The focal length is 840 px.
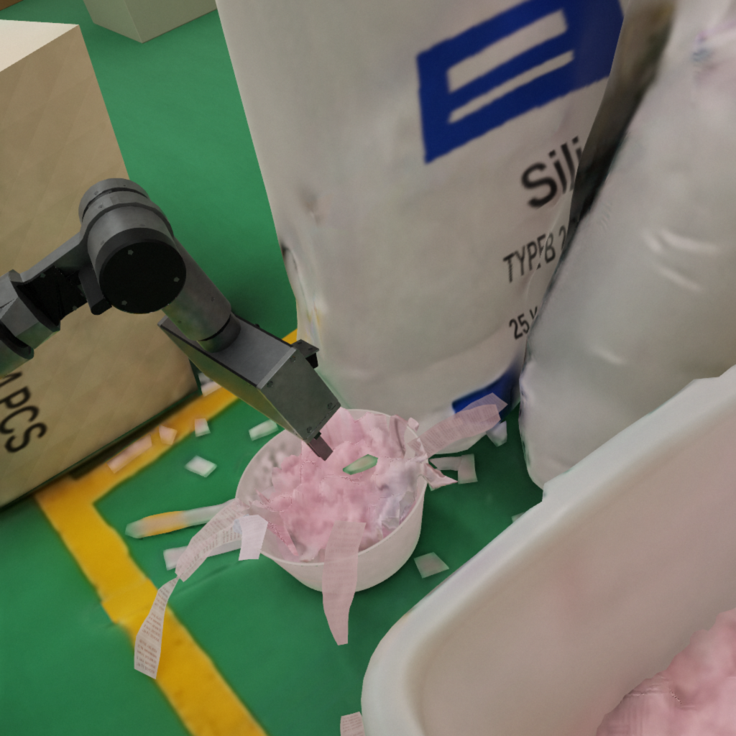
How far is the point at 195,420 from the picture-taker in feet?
3.441

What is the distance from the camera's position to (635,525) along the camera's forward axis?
441mm

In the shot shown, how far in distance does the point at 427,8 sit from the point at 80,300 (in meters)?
0.293

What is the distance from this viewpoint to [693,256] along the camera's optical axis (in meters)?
0.556

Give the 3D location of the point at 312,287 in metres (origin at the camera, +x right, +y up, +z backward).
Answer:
(-0.051, 0.074, -0.767)

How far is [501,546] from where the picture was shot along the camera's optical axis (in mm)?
409

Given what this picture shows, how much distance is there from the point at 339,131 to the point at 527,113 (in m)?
0.140

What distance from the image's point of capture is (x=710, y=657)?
1.621 feet

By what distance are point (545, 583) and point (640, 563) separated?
73mm

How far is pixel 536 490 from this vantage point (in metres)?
0.831

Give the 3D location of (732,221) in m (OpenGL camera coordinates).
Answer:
(0.226, 0.091, -0.518)

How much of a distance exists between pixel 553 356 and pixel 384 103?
302 mm

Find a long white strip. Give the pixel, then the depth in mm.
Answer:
(192, 517), 919 mm

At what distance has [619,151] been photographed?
1.968 feet

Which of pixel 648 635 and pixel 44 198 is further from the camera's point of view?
pixel 44 198

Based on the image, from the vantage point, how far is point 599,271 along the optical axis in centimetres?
64.2

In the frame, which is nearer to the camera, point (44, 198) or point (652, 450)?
point (652, 450)

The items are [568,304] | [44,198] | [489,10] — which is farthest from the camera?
[44,198]
